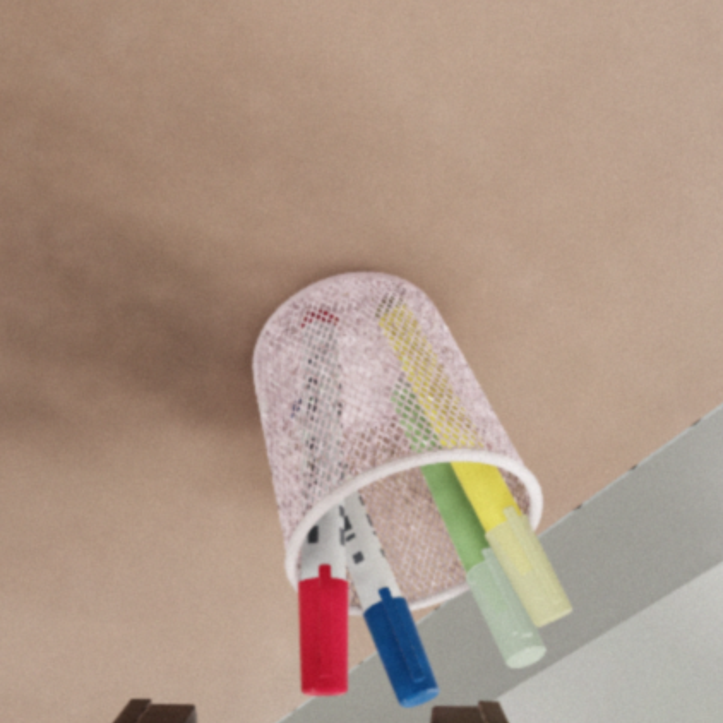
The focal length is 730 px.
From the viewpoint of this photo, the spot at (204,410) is 31 centimeters away.
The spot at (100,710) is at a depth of 45 centimeters.
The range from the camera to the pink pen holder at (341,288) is 28 centimeters.
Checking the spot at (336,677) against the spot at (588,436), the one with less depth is the spot at (336,677).
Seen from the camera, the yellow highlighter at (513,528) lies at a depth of 24 centimeters.
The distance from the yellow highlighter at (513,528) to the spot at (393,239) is 11 centimeters.
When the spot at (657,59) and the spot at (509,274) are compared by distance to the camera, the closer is the spot at (657,59).
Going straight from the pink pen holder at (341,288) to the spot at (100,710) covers 35 centimeters.
